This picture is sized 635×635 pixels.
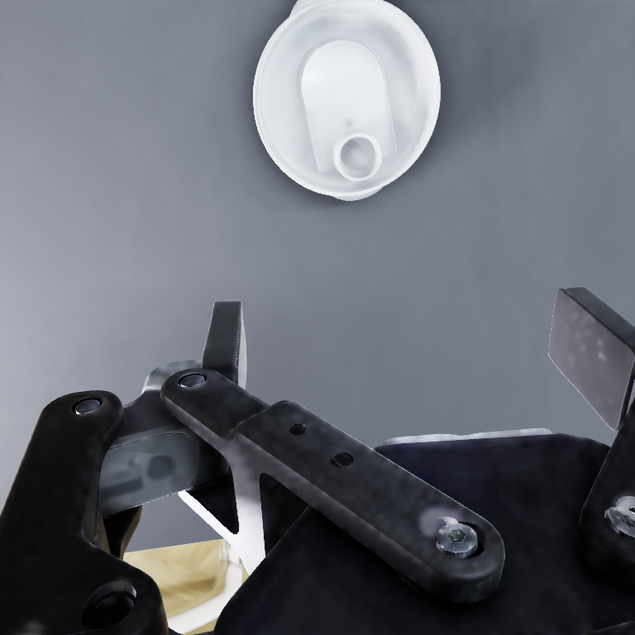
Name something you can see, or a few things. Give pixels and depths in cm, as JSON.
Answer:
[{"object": "plastic mug lid", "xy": [325, 69], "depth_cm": 26.8}]

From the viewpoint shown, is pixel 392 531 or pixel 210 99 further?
pixel 210 99

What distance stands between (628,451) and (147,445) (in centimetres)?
8.0

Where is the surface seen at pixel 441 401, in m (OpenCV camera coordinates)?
(0.077, 0.052, 0.363)

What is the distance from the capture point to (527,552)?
77 millimetres

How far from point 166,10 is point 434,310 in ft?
0.673

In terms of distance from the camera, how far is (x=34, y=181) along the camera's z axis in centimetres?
29.4

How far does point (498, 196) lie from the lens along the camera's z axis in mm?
310

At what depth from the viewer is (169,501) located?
0.385m

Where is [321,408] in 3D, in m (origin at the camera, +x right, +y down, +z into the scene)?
(0.002, 0.056, 0.360)

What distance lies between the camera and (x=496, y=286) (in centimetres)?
33.2

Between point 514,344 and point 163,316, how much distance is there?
207 mm

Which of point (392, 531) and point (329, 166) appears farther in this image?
point (329, 166)

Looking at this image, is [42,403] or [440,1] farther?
[42,403]

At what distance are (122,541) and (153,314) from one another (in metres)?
0.234

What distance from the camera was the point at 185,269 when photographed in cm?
31.8

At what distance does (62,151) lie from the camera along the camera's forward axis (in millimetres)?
289

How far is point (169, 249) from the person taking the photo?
31.3cm
